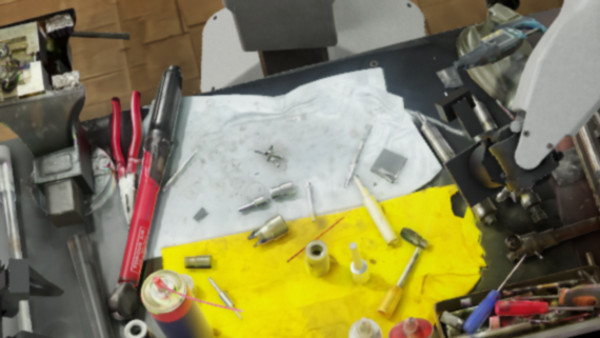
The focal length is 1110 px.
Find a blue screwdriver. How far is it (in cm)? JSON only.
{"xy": [473, 323], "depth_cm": 143.2}
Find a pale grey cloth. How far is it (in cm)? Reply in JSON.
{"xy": [322, 113], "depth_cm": 161.7}
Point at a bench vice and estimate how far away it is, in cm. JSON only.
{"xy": [52, 143], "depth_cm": 154.0}
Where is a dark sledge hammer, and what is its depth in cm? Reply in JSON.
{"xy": [88, 281], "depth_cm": 151.1}
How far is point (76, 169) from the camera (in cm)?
153.8
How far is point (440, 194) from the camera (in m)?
1.55
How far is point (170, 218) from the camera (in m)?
1.57
